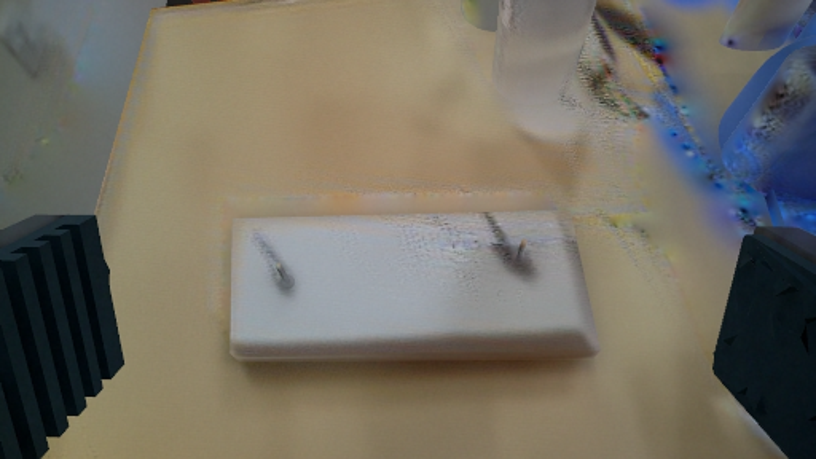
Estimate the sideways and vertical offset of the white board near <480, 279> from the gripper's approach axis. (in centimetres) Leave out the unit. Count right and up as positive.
(+4.0, -10.4)
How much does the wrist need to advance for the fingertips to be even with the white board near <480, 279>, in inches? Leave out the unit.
9.0
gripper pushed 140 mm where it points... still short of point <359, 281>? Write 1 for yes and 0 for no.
1
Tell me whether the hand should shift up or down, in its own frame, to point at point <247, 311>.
down
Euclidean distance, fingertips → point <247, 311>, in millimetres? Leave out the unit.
271
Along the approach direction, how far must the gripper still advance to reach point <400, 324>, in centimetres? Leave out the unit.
20.9
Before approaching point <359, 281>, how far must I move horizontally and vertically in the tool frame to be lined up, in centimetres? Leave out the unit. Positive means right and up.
(-3.4, -10.7)
